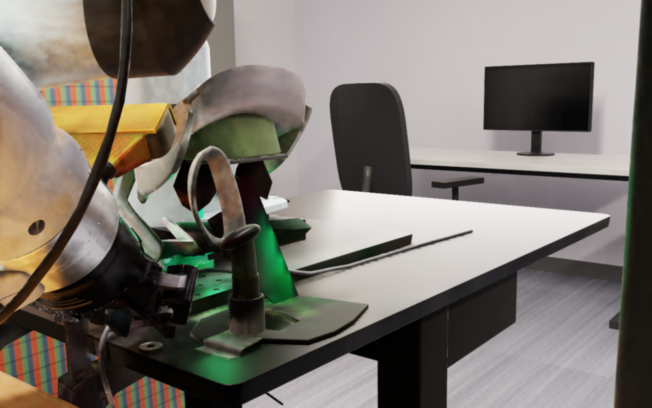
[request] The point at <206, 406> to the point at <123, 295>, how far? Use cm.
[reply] 77.5 cm.
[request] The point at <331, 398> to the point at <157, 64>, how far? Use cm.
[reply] 217.7 cm.
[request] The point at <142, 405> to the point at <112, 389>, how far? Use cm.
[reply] 122.5 cm.
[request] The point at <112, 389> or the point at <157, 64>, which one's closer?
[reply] The point at <157, 64>.
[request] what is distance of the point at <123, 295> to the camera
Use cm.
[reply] 47.5 cm.
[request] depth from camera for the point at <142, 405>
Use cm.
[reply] 176.9 cm.
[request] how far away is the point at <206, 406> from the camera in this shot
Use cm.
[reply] 119.0 cm.
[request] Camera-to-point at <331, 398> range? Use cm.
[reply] 239.2 cm.
